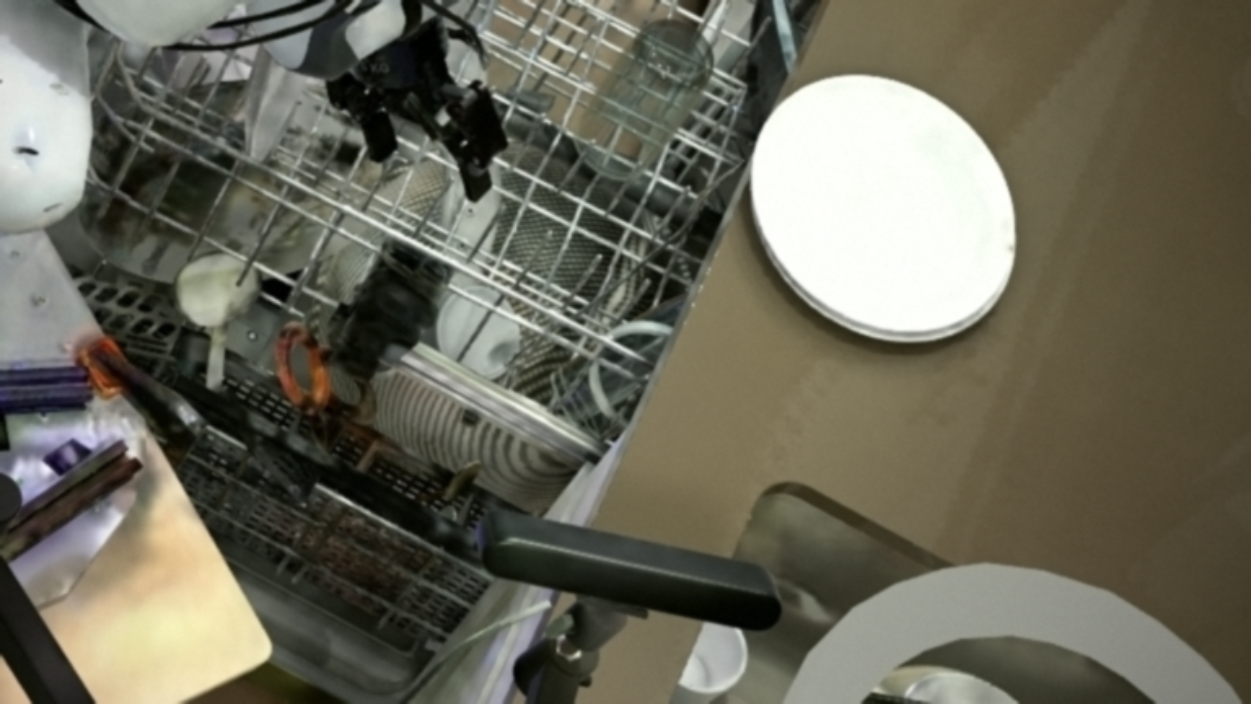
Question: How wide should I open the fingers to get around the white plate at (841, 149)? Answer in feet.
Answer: 0.7 feet

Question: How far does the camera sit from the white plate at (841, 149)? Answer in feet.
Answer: 11.7 feet

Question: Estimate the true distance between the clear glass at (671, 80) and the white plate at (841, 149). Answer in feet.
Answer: 0.8 feet

